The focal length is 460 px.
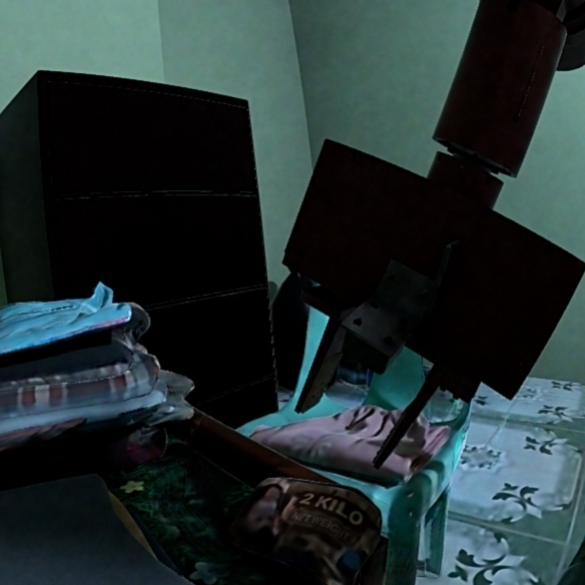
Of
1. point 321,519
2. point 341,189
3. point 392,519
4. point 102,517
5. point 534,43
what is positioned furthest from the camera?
point 392,519

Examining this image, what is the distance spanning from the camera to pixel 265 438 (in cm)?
68.5

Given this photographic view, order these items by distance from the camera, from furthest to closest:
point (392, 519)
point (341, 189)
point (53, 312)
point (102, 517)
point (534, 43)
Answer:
1. point (392, 519)
2. point (53, 312)
3. point (102, 517)
4. point (341, 189)
5. point (534, 43)

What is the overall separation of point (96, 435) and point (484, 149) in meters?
0.43

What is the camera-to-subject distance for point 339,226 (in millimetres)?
236

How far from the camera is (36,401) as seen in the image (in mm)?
370

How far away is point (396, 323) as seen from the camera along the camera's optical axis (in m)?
0.21

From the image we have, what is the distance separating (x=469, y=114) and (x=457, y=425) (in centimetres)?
62.1

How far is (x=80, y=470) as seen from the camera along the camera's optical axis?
413mm

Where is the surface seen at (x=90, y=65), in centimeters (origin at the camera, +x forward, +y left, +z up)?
(137.1, 66.1, 81.4)

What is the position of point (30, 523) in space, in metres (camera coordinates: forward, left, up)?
(0.257, 0.182, -0.159)

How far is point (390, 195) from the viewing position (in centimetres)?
22.0

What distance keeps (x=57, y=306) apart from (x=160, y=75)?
1412 mm

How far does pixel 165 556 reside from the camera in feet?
0.87

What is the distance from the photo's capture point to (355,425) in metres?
0.78

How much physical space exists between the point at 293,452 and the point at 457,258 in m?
0.51

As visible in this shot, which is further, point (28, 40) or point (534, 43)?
point (28, 40)

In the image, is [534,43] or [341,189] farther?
[341,189]

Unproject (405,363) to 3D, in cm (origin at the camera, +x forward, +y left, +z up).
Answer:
(90.8, -22.9, -13.7)

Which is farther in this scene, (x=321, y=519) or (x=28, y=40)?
(x=28, y=40)

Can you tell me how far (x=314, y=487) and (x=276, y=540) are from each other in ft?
0.18

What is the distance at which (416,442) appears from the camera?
651mm

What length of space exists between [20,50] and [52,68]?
5.08 inches
